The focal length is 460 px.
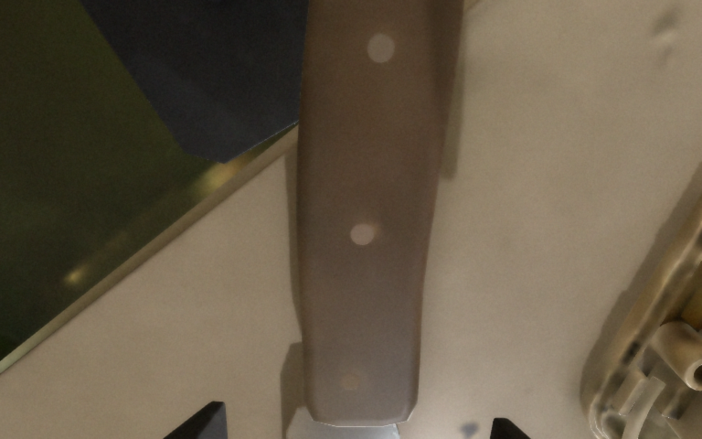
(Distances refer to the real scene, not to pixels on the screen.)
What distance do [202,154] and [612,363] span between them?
0.956 meters

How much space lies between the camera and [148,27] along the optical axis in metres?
0.896

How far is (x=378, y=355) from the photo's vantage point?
11.5cm

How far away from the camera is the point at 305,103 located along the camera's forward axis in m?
0.092

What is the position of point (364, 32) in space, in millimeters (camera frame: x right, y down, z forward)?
(2, -35, 87)

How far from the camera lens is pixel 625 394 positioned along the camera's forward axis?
12.4 cm

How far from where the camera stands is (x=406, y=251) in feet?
0.341

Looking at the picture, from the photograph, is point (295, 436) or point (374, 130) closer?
point (374, 130)

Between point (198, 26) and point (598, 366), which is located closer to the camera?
point (598, 366)

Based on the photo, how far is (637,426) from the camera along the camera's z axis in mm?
124

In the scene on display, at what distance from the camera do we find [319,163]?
0.096 m

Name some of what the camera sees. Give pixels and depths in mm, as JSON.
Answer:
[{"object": "knife", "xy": [388, 72], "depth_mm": 89}, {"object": "white cord", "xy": [654, 390], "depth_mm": 122}]

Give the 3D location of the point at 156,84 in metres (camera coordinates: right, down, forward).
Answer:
(-0.392, -0.272, 0.934)

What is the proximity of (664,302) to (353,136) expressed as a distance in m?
0.091

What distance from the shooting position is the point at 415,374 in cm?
11.7

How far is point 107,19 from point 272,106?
0.351 m

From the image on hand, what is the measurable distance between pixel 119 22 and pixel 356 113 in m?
0.987

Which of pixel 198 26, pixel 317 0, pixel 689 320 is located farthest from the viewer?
pixel 198 26
